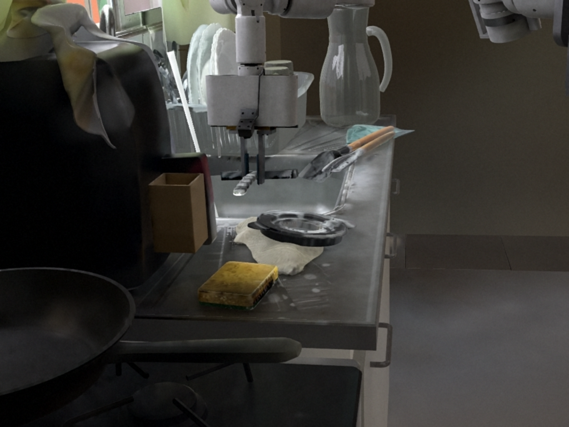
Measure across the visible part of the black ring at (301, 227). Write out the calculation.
Actual size: about 12.6 cm
Edges: (256, 220), (343, 235)
Apparent size = sqrt((343 - 256)^2 + (235 - 220)^2) = 88 px
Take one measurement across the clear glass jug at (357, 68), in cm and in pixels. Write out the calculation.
Actual size: about 16.6 cm
Edges: (323, 64), (391, 72)
Apparent size = sqrt((391 - 323)^2 + (72 - 64)^2) = 68 px
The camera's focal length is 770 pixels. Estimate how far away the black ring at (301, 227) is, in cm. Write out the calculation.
Distance = focal length * actual size / apparent size = 770 * 12.6 / 88 = 110.2 cm
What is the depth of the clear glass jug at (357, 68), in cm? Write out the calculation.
Distance = focal length * actual size / apparent size = 770 * 16.6 / 68 = 188.0 cm
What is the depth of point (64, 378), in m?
0.634
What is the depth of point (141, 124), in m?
0.929
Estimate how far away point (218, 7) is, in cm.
137.4
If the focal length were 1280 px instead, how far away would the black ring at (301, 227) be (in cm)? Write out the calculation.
Distance = focal length * actual size / apparent size = 1280 * 12.6 / 88 = 183.3 cm
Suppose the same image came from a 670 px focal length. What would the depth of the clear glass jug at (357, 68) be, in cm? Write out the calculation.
Distance = focal length * actual size / apparent size = 670 * 16.6 / 68 = 163.6 cm
